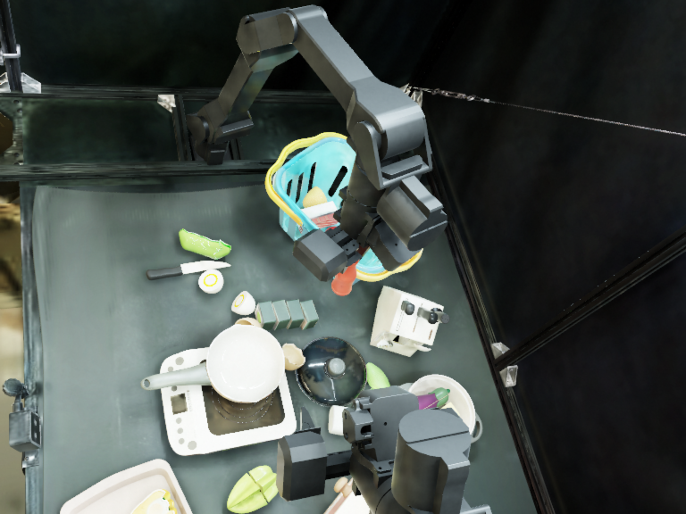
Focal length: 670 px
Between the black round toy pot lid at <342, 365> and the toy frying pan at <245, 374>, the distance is 15.6 cm.
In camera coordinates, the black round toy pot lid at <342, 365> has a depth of 105.4 cm.
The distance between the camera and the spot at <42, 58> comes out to 111.3 cm.
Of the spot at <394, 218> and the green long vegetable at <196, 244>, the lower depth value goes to the spot at <394, 218>.
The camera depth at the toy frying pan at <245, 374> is 99.5 cm.
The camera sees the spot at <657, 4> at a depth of 81.0 cm.
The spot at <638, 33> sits 84.1 cm from the camera.
